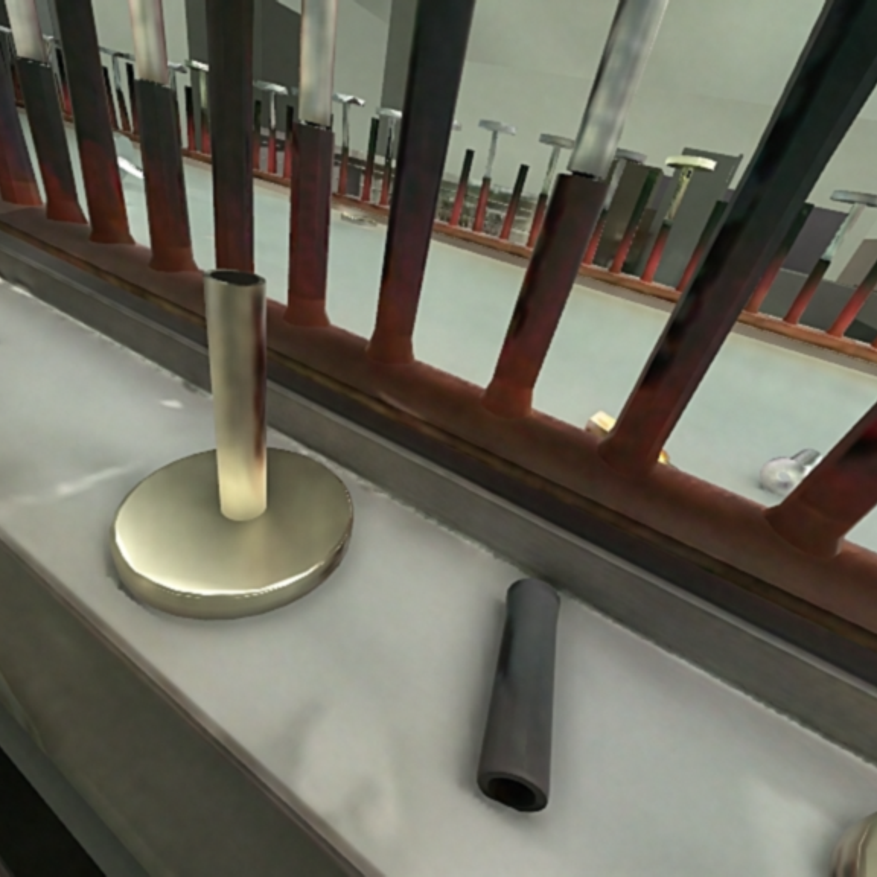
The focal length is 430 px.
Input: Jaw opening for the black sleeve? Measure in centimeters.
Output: Looks like 1.4 cm.
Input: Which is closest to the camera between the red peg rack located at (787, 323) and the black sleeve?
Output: The black sleeve is the nearer one.
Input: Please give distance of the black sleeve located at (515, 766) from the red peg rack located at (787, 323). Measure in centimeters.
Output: It comes to 75.5 cm.
